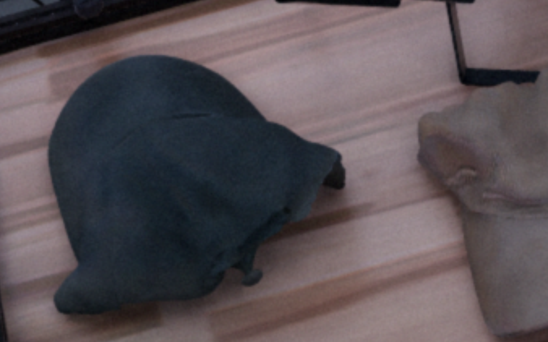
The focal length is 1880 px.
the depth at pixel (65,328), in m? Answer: 1.23 m
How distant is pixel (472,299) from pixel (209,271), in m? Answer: 0.17 m
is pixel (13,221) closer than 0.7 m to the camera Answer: no
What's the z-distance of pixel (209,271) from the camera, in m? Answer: 1.19 m
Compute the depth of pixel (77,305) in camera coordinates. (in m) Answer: 1.23 m
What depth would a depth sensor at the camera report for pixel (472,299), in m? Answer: 1.19 m
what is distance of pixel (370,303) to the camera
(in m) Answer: 1.20 m
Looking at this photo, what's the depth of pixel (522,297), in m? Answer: 1.15 m
